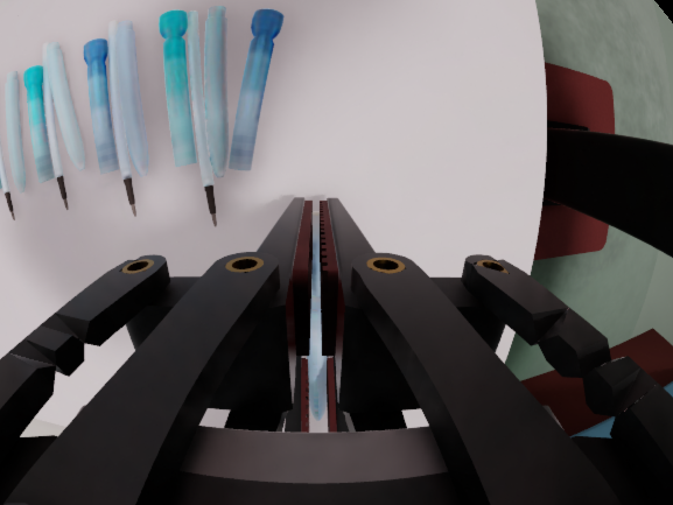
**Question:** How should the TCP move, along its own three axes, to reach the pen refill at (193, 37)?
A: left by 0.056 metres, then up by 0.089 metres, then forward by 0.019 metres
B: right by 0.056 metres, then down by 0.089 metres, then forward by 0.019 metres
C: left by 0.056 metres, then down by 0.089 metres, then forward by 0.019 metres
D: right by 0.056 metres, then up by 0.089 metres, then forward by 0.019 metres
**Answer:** A

